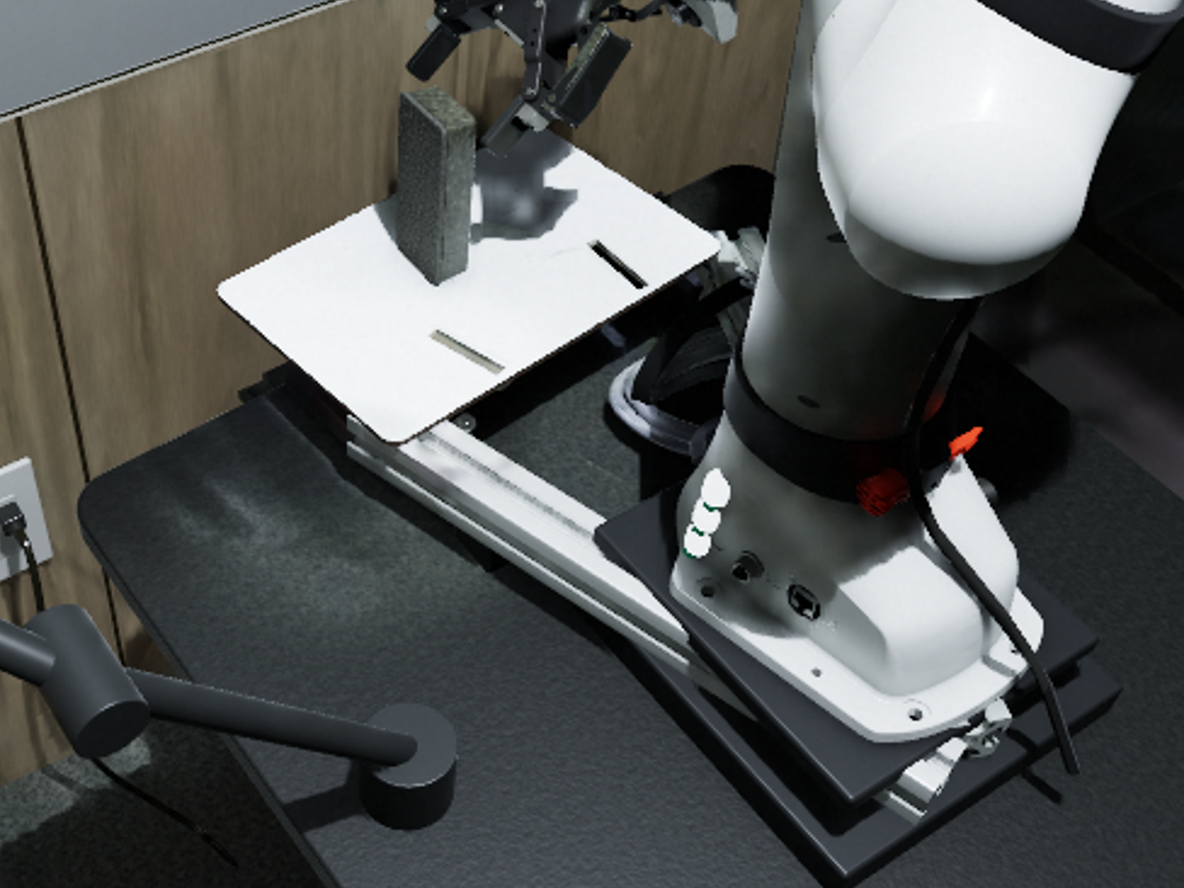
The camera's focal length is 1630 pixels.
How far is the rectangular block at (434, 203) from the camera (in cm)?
110.3
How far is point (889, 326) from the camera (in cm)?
78.9
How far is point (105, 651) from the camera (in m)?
0.702
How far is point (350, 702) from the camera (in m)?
0.985
